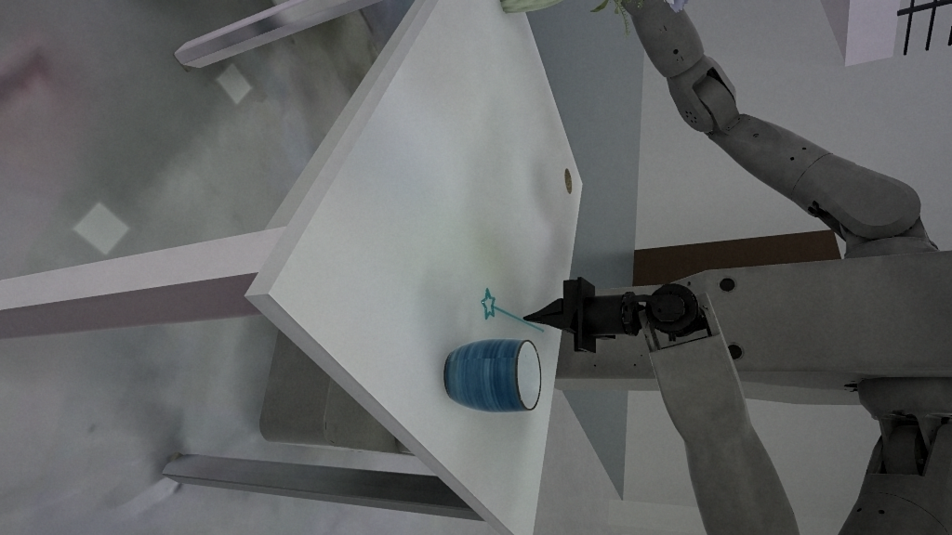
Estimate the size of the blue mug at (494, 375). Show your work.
Actual size ≈ 11.3 cm
Opposite edges: (443, 375), (540, 375)
Size in the image = 540 − 443 = 97 px
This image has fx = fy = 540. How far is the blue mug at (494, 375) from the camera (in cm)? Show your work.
Depth = focal length × actual size ÷ size in the image = 540 × 11.3 ÷ 97 = 62.9 cm
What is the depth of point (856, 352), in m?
0.835
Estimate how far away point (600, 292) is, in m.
1.112
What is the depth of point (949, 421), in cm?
85.6
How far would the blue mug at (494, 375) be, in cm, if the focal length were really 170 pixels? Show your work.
Depth = focal length × actual size ÷ size in the image = 170 × 11.3 ÷ 97 = 19.8 cm
